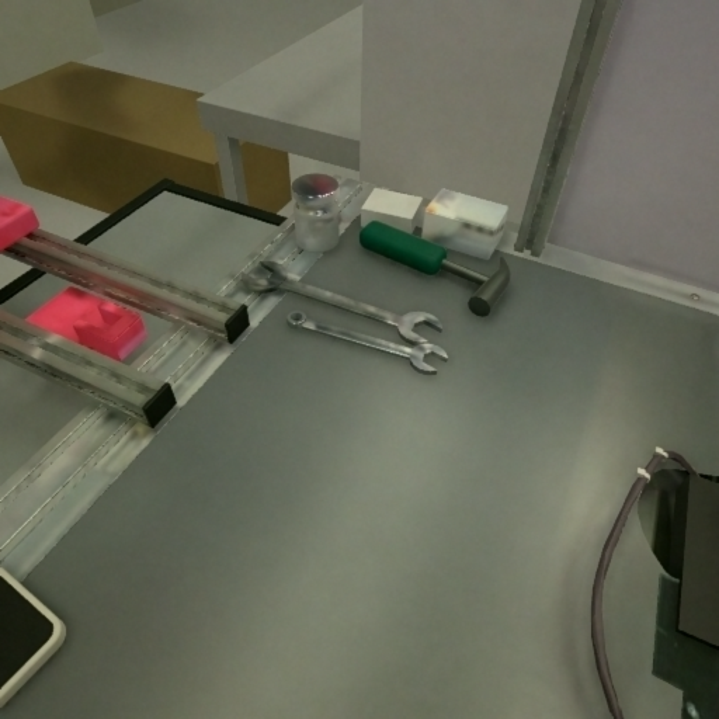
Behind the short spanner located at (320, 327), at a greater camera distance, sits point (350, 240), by 106 mm.
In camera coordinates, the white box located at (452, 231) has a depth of 599 mm.
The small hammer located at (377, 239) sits 590 mm from the camera.
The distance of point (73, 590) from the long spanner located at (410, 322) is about 343 mm.
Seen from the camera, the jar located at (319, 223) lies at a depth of 579 mm.
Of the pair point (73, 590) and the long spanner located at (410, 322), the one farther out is the long spanner located at (410, 322).
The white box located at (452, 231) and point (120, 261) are 345 mm apart.
